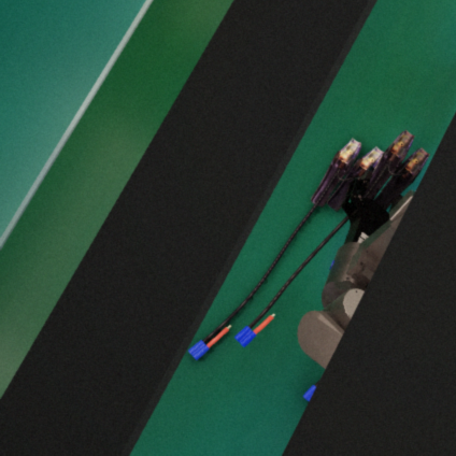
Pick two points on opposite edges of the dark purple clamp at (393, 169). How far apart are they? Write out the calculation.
Actual span ~ 5.6 cm
Edges: (379, 159), (411, 182)
Span in the image = sqrt((411 - 379)**2 + (182 - 159)**2) = 39 px
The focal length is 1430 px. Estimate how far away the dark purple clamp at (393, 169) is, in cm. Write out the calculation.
Depth = focal length * actual span / span in the image = 1430 * 5.6 / 39 = 205.3 cm
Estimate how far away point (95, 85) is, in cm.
221.9
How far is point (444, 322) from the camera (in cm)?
72.5
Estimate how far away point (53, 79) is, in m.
2.22
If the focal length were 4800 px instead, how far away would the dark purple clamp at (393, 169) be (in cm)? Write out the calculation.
Depth = focal length * actual span / span in the image = 4800 * 5.6 / 39 = 689.2 cm
